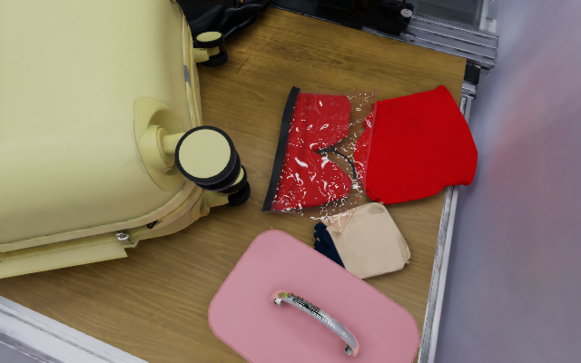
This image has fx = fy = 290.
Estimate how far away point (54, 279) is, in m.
0.428
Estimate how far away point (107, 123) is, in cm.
25.8
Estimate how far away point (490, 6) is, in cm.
76.3
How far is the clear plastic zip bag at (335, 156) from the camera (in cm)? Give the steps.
Real span ≈ 15.1 cm
Opposite edges: (277, 144), (367, 164)
Span in the image = √((367 - 277)² + (164 - 144)²) = 92 px
Distance from the camera = focal length × real span / span in the image = 290 × 15.1 / 92 = 47.6 cm
